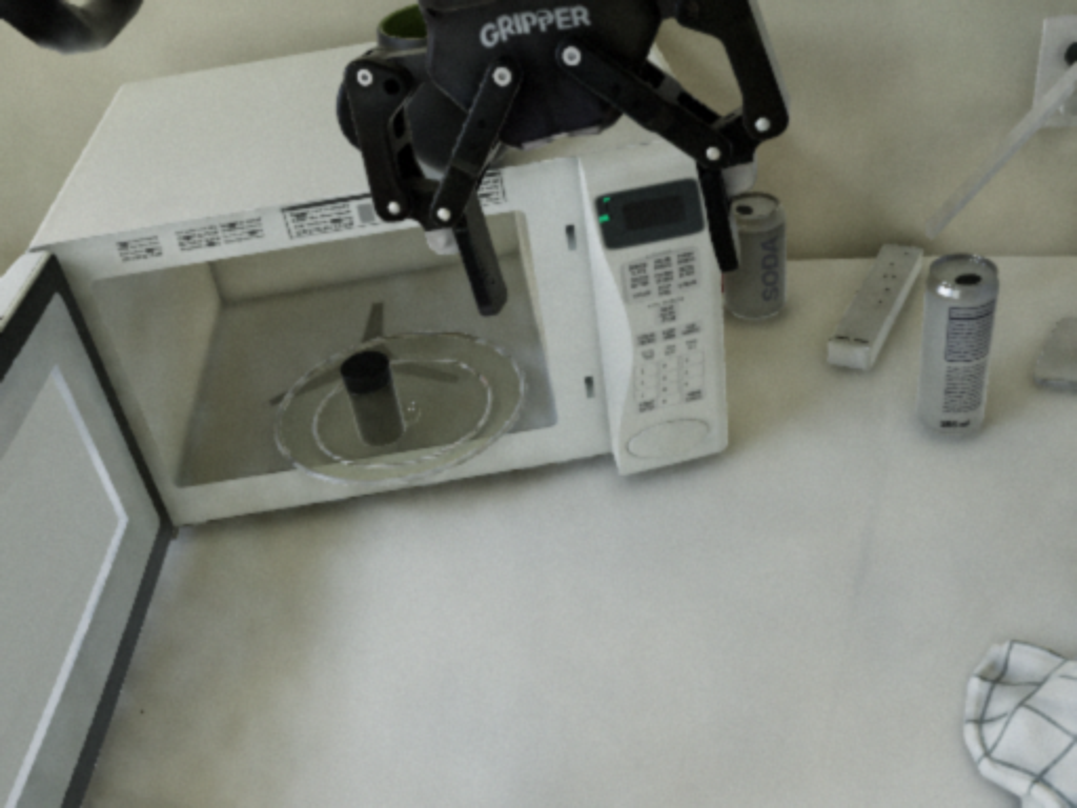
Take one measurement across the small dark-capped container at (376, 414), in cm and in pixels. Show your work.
Actual span: about 4.1 cm
Edge pixels: (355, 420), (401, 408)
Span in the image = sqrt((401 - 355)^2 + (420 - 408)^2) = 48 px
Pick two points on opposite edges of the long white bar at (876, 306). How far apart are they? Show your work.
Actual span: about 4.6 cm
Edge pixels: (854, 295), (895, 316)
Span in the image = sqrt((895 - 854)^2 + (316 - 295)^2) = 46 px
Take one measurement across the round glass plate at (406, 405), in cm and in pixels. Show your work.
Actual span: about 23.2 cm
Edge pixels: (275, 439), (525, 376)
Span in the image = sqrt((525 - 275)^2 + (439 - 376)^2) = 258 px
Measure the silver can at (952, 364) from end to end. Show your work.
Actual span: about 16.2 cm
Edge pixels: (944, 435), (966, 252)
Span in the image = sqrt((966 - 944)^2 + (435 - 252)^2) = 184 px
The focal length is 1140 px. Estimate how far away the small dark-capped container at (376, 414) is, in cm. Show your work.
Distance = focal length * actual span / span in the image = 1140 * 4.1 / 48 = 97.4 cm
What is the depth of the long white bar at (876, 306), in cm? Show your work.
Distance = focal length * actual span / span in the image = 1140 * 4.6 / 46 = 114.0 cm
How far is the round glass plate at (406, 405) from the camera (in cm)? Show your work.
Distance = focal length * actual span / span in the image = 1140 * 23.2 / 258 = 102.5 cm
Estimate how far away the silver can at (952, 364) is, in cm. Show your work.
Distance = focal length * actual span / span in the image = 1140 * 16.2 / 184 = 100.4 cm
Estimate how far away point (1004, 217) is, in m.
1.242
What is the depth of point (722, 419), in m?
0.997
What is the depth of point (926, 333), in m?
0.966
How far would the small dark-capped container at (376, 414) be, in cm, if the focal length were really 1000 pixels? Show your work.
Distance = focal length * actual span / span in the image = 1000 * 4.1 / 48 = 85.4 cm
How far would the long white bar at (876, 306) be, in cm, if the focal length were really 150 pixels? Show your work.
Distance = focal length * actual span / span in the image = 150 * 4.6 / 46 = 15.0 cm
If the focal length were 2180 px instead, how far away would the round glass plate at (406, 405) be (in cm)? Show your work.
Distance = focal length * actual span / span in the image = 2180 * 23.2 / 258 = 196.0 cm
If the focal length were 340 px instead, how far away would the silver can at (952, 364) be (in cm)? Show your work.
Distance = focal length * actual span / span in the image = 340 * 16.2 / 184 = 29.9 cm
